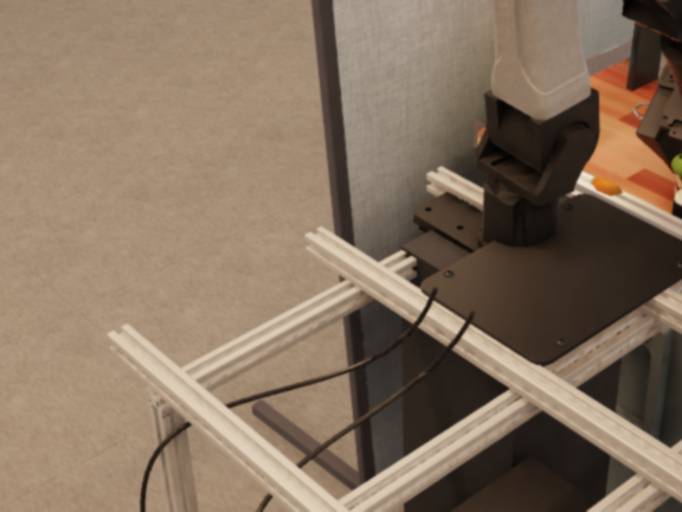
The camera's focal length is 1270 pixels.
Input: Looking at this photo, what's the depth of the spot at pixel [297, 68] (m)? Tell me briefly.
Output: I'd say 2.67 m.
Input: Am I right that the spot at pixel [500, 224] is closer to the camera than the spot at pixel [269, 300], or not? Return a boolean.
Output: True
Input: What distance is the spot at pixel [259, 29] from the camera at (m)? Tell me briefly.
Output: Close to 2.84 m.
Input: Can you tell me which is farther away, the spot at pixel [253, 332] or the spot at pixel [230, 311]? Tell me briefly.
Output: The spot at pixel [230, 311], I'd say.
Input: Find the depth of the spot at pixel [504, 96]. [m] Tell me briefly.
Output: Depth: 1.01 m.
